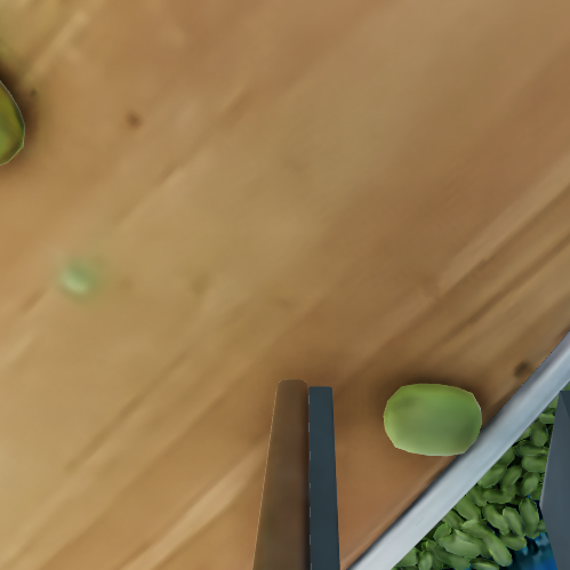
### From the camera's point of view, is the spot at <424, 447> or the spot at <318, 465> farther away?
the spot at <424, 447>

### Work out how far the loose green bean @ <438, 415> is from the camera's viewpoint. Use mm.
136 mm

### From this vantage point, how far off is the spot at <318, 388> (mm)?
126 mm

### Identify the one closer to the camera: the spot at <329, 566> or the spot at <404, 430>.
the spot at <329, 566>

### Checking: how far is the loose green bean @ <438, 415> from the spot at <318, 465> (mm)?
28 mm

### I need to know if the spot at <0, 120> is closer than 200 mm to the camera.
yes

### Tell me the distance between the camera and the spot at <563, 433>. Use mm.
125 mm

